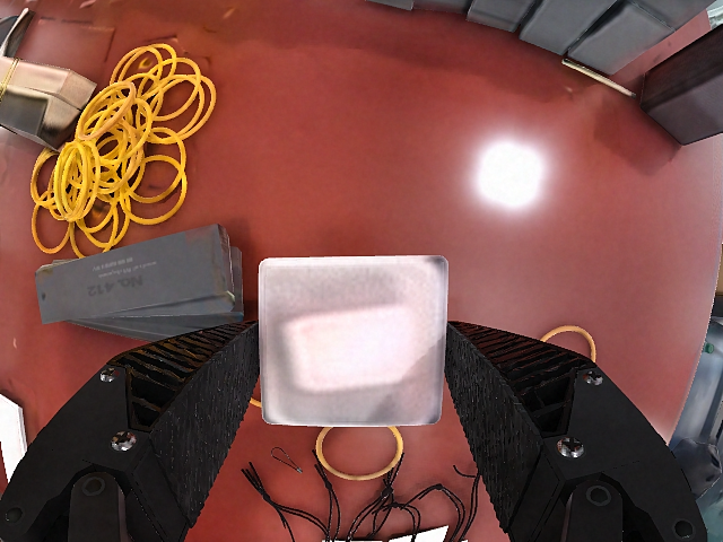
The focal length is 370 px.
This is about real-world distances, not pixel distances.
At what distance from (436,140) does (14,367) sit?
34.6cm

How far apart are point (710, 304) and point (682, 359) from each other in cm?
5.1

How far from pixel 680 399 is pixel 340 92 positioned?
0.324m

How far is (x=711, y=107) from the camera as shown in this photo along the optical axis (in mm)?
138

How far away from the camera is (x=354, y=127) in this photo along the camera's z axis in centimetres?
18.9

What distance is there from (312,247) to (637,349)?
21.9cm

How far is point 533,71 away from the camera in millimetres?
189

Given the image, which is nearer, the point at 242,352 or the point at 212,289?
the point at 242,352

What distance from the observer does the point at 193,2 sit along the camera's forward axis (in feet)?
0.609

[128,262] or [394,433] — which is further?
[394,433]

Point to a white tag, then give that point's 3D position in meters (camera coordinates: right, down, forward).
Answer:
(430, 536), at (0.045, 0.171, 0.190)

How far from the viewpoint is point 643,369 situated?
0.634 feet

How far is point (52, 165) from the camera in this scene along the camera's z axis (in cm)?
18.7

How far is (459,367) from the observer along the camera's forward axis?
9.5cm

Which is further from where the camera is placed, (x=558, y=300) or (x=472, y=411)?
(x=558, y=300)

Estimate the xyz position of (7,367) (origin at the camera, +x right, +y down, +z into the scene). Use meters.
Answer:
(-0.284, 0.077, 0.189)

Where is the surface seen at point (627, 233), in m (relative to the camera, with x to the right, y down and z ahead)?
(0.170, -0.024, 0.191)

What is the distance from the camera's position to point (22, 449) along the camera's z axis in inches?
7.09
